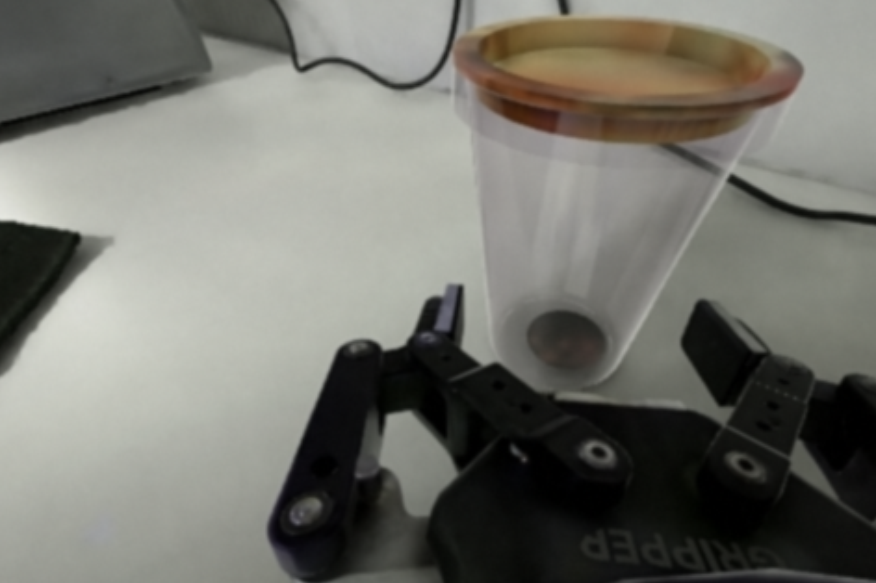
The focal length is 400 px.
Which way should I jog the tool to line it up with point [284, 262], left or right?
(1) right
(2) left
=> 2
Where do I need to move, side to side and up and down, to be pointing at point [869, 136]?
(1) right: 26 centimeters / down: 4 centimeters
(2) left: 26 centimeters / up: 4 centimeters
(3) left: 26 centimeters / down: 4 centimeters
(4) right: 26 centimeters / up: 4 centimeters
=> 4
How much further along its pointing direction must the tool tip go to reach the level of point [284, 262]?
(1) 19 centimeters
(2) 9 centimeters
=> 2
